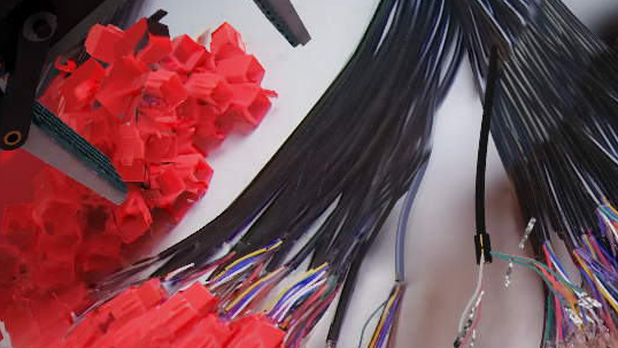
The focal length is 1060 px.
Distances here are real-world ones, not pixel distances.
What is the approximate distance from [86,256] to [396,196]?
0.185 metres

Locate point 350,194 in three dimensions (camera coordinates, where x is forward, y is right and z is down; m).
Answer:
(0.581, 0.023, 0.011)

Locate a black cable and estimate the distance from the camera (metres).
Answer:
(484, 258), 0.508 metres

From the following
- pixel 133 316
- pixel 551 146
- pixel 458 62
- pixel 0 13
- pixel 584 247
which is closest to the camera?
pixel 0 13

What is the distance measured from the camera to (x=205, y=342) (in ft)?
1.746

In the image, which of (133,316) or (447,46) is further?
(447,46)

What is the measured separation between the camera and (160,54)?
0.568 m

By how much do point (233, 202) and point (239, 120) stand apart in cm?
7.0

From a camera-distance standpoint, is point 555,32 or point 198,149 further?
point 198,149

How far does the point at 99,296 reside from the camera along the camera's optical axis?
631 mm

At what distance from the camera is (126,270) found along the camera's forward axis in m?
0.620

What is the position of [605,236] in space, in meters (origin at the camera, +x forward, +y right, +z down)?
(0.491, 0.138, 0.029)

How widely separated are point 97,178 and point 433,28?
0.283 metres

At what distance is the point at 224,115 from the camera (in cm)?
65.7

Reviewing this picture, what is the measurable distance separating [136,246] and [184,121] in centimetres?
8.5

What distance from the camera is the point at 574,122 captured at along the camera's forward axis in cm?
52.4

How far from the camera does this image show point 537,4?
23.30 inches

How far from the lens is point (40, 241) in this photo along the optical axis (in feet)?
2.001
